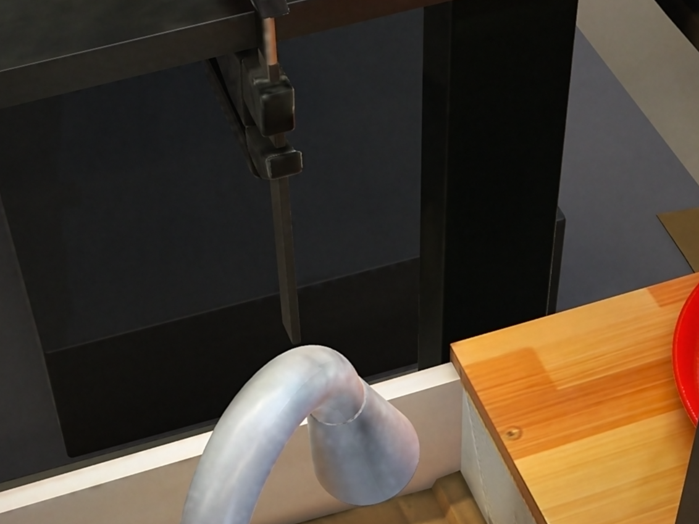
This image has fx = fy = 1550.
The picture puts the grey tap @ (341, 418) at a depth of 0.5 meters.
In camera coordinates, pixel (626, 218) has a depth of 1.6 meters.
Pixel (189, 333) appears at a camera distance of 1.4 meters.
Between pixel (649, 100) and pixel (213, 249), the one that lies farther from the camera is pixel (649, 100).
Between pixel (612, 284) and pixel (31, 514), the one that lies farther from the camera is pixel (612, 284).
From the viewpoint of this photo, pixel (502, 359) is 0.7 meters away.
